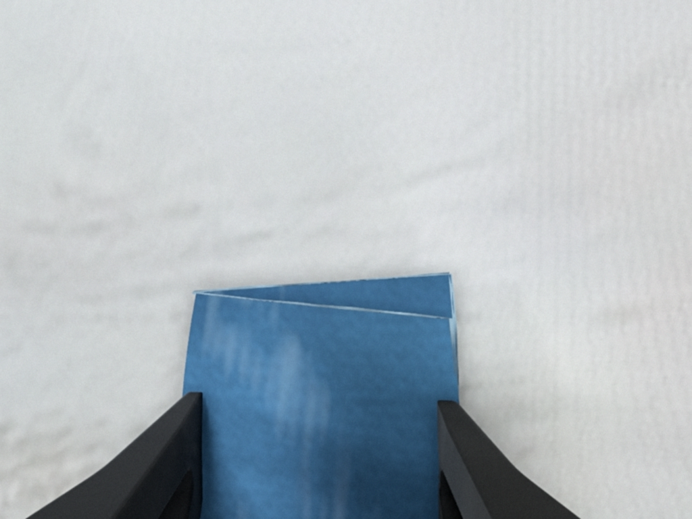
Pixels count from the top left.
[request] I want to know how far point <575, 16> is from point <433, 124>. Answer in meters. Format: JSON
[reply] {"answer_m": 0.04}
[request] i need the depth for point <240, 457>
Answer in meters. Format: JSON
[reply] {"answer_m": 0.13}
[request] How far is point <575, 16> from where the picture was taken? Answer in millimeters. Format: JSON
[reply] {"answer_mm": 142}
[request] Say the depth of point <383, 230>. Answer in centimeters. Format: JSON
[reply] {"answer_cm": 15}
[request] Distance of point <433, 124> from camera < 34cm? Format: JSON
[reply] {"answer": true}
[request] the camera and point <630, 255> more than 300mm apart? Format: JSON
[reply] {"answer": false}
